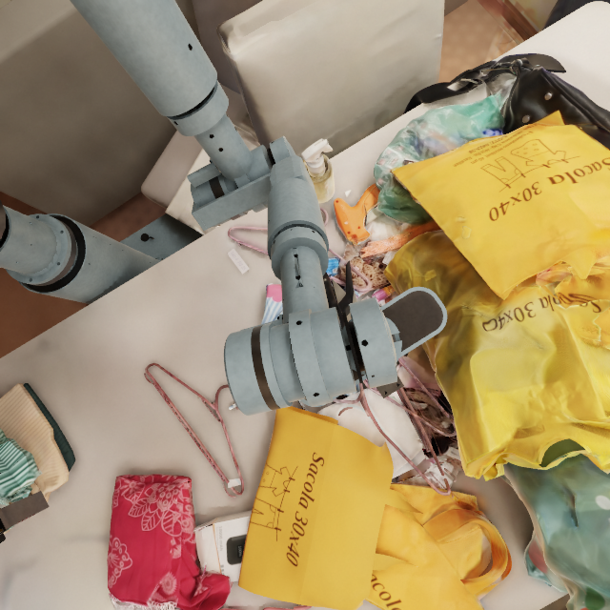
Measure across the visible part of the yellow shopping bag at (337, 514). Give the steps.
Actual size ≈ 29.2 cm
Endpoints: (315, 606), (357, 433)
Size in pixels = √((357 - 315)² + (606 - 433)²) = 178 px
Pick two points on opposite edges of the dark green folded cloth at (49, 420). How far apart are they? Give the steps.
Actual size ≈ 18.7 cm
Endpoints: (32, 388), (73, 465)
Size in pixels = √((73 - 32)² + (465 - 388)²) = 87 px
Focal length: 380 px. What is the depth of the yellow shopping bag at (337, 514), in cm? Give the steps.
Depth = focal length · actual size / size in pixels = 380 · 29.2 / 178 = 62.3 cm
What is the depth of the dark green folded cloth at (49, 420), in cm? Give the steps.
Depth = focal length · actual size / size in pixels = 380 · 18.7 / 87 = 81.7 cm
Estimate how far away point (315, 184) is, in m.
0.690
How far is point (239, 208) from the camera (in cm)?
48.0
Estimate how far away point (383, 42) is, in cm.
77.8
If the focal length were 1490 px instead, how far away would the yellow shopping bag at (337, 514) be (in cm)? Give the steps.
Depth = focal length · actual size / size in pixels = 1490 · 29.2 / 178 = 244.4 cm
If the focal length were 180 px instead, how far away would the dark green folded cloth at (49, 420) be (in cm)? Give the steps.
Depth = focal length · actual size / size in pixels = 180 · 18.7 / 87 = 38.7 cm
